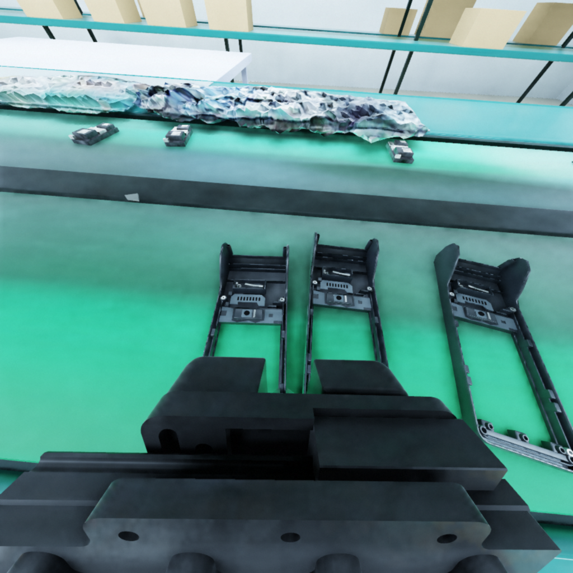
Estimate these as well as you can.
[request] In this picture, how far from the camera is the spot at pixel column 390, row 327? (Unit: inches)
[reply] 7.1 inches.
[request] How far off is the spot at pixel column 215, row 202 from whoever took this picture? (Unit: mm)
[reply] 272 millimetres.
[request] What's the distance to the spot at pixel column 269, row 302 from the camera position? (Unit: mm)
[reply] 188 millimetres.
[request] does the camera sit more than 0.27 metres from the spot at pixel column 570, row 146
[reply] Yep.
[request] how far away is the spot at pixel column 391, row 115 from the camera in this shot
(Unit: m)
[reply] 0.370 metres.
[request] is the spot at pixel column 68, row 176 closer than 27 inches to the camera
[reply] Yep.
